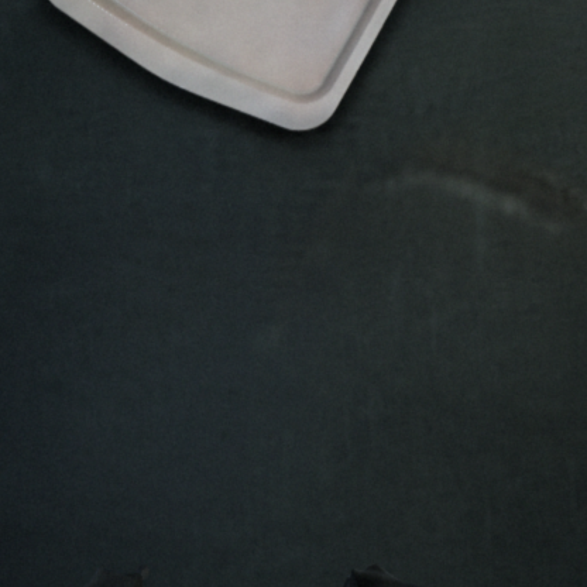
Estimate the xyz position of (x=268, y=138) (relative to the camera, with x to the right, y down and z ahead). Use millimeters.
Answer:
(-12, -72, 314)

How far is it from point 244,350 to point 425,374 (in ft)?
0.278

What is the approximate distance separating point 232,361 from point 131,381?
48 mm

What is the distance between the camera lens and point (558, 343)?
320mm

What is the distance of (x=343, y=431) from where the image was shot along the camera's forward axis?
0.314 metres

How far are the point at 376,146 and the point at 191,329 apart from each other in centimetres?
12.1

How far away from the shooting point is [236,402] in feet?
1.022

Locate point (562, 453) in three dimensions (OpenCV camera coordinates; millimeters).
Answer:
(124, 74, 319)

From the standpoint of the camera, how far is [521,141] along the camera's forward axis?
32.1cm

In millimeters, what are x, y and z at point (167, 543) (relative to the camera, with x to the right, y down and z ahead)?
(-59, 117, 309)

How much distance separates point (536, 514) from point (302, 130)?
20.7 centimetres

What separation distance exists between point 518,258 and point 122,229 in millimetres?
185

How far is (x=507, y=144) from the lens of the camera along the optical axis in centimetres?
32.0

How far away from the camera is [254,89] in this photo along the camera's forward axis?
302 mm

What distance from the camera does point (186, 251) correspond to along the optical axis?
0.311 metres

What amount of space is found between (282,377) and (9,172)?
159mm

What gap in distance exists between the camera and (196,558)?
309mm

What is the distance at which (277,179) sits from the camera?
314mm
